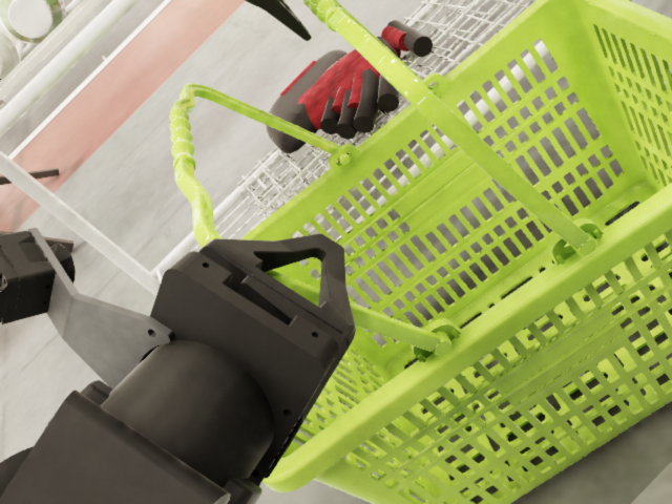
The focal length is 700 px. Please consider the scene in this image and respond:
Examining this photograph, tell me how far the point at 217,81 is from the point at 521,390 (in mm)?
1308

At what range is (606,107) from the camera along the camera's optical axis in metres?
0.557

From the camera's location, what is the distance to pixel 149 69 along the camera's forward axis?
2080 mm

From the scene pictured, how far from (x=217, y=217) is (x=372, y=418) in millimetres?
523

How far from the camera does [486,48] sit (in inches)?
20.78

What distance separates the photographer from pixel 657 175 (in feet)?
1.823

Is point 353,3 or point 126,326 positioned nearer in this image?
point 126,326

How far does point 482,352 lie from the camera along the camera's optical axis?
35.6 cm

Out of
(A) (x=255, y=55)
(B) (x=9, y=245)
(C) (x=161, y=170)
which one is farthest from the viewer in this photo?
(A) (x=255, y=55)

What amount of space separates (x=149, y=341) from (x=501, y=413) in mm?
237

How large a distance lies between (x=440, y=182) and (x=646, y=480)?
0.262 metres

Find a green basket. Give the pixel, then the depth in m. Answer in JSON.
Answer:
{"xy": [641, 232], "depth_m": 0.334}

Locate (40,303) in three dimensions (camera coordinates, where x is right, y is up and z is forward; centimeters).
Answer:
(-11.6, -2.0, 27.5)

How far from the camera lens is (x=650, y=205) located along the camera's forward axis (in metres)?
0.336

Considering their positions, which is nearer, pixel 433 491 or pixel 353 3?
pixel 433 491

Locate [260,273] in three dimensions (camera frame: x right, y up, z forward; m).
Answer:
(-0.028, -0.008, 0.265)

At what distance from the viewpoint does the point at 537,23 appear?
0.524 meters

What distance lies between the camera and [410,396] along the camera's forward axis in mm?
362
